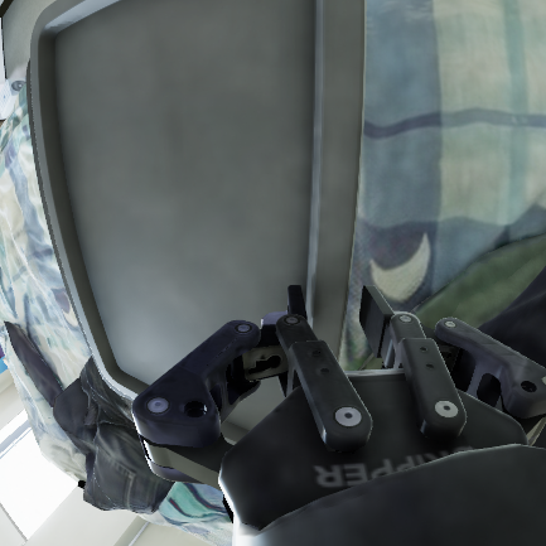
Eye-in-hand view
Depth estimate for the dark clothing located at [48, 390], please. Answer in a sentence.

It's roughly 64 cm from the lens.

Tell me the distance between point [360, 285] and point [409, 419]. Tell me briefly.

Around 19 cm.

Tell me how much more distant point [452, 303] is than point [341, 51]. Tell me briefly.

By about 11 cm.

